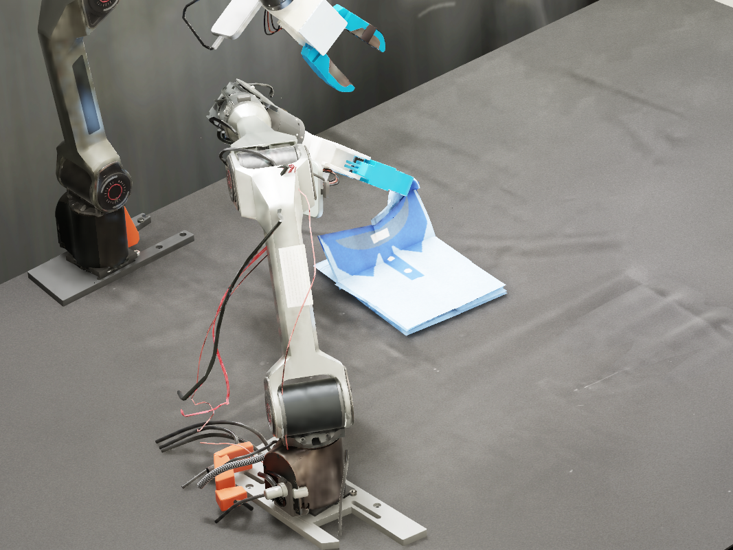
Is the polo shirt at pixel (418, 290) at less than 300 cm from the camera?
Answer: nope
Tell me the distance from the camera to the surface at (510, 294).
Answer: 449 cm
What is the distance between the surface at (510, 294) and the polo shirt at pixel (418, 290), measured point to point?
Answer: 12 cm
